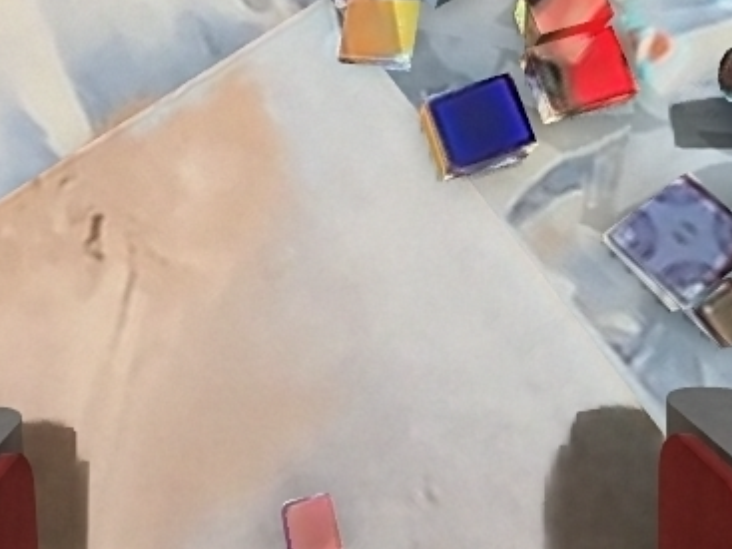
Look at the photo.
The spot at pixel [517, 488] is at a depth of 5.6 inches.
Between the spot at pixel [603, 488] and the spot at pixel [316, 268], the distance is 3.2 inches.
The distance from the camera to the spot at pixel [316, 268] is 5.8 inches.
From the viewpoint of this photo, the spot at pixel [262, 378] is 5.6 inches away.
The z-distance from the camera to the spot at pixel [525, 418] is 5.7 inches.
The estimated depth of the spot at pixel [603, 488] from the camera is 5.7 inches.
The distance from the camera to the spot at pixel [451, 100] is 5.8 inches.
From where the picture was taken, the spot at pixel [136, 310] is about 5.6 inches away.
